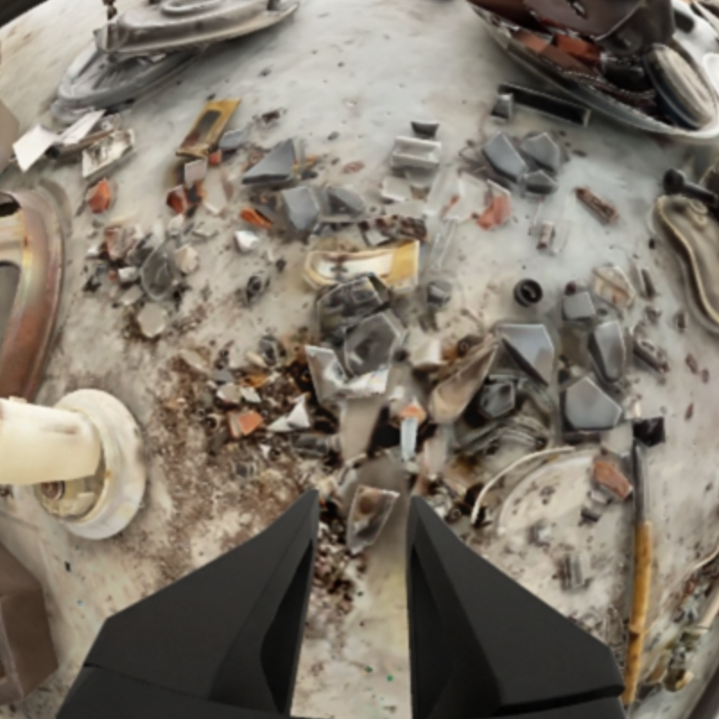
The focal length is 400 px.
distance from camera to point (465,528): 6.2 inches
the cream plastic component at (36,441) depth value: 4.3 inches
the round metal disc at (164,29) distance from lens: 7.7 inches
